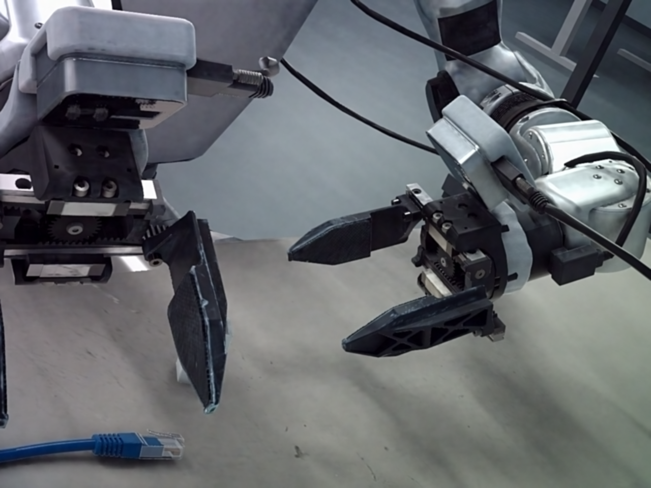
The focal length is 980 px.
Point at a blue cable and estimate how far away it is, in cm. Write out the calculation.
Position in the image: (169, 449)
Endpoints: (18, 446), (182, 443)
Size in pixels = √((182 − 18)² + (446 − 443)²) = 164 px
Actual size ≈ 7.3 cm
Depth = focal length × actual size / size in pixels = 980 × 7.3 / 164 = 43.6 cm
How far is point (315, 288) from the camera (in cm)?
64.9
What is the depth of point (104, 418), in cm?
46.5
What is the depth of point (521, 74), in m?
0.708
